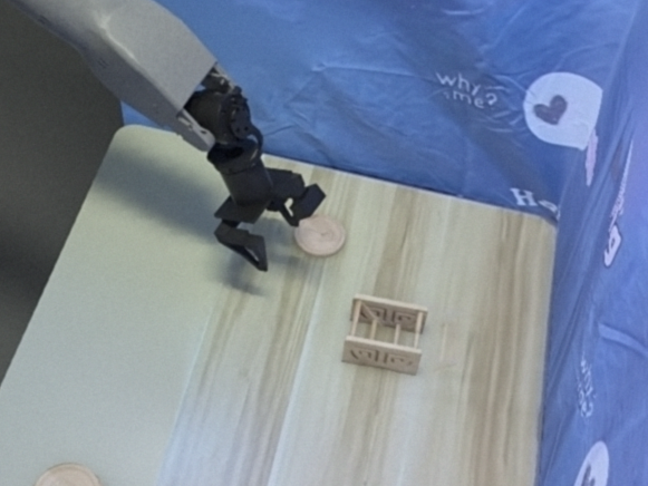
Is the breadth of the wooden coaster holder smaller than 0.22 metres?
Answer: Yes
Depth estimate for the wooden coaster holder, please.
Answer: 1.30 metres
